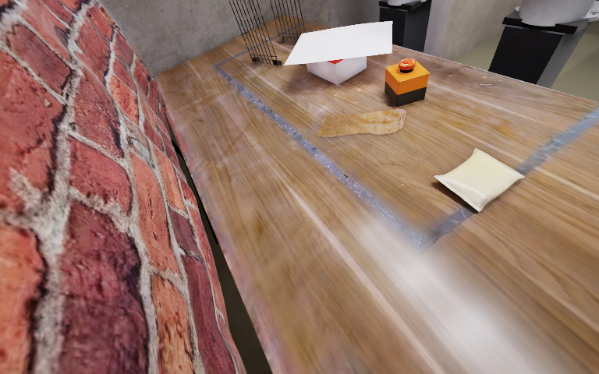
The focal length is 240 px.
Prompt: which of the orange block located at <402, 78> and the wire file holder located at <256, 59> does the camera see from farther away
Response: My answer is the wire file holder.

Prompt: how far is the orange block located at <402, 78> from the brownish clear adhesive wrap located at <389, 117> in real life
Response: ~8.5 centimetres

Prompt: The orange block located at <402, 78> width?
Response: About 9.6 centimetres.

